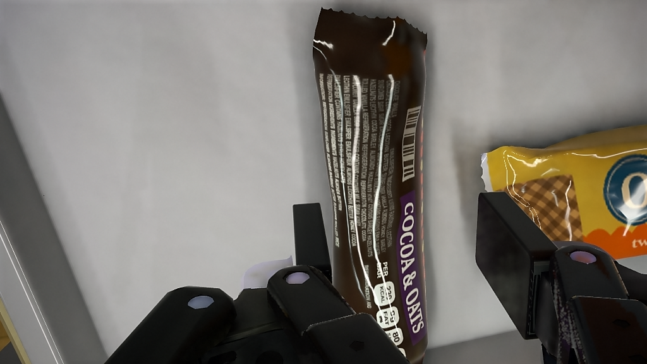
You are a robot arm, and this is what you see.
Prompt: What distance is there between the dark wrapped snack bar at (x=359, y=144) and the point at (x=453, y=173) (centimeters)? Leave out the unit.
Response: 4.7

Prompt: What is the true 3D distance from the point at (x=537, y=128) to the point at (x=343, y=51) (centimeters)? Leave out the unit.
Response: 7.8

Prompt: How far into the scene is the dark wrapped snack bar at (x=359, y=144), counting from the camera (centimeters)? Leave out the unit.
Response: 19.7

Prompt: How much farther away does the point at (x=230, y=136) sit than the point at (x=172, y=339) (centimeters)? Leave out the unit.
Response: 11.2

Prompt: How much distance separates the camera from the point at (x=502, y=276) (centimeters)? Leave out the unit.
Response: 15.3

